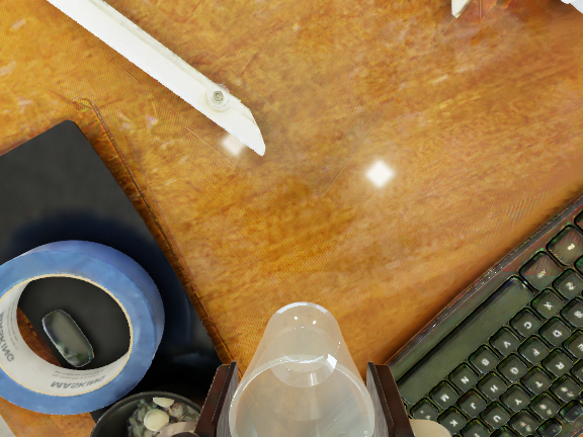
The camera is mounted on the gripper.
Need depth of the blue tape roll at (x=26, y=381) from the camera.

9.4 in

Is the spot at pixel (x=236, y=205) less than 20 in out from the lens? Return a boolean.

true

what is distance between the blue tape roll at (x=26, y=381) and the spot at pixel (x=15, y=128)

6.2 in

